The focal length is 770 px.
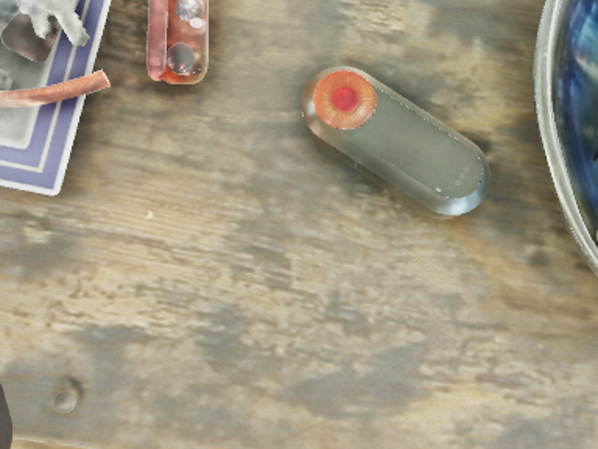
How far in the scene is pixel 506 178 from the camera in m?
0.37

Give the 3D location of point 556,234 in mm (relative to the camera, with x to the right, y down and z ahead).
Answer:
(123, 5, 367)

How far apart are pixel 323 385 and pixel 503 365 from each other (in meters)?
0.08

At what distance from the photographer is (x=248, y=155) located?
14.40 inches

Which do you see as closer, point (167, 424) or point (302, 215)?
point (167, 424)

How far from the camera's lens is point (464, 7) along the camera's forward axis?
392 mm

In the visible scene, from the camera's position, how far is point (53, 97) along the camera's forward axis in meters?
0.34

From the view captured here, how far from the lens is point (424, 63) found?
1.258 feet

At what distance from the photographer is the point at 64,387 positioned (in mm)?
335

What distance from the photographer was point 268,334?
1.137ft

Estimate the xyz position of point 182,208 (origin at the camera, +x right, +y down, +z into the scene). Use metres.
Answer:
(-0.054, -0.008, 0.358)

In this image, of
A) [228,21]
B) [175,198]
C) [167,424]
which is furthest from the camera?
[228,21]

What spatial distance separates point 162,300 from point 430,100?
161 millimetres

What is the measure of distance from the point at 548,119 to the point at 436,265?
0.08 metres

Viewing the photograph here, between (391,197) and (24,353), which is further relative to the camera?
(391,197)

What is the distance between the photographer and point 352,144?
0.35 m

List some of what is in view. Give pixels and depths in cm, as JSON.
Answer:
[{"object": "copper-pink strap", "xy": [63, 91], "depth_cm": 33.2}]

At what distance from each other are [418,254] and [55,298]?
0.17 metres
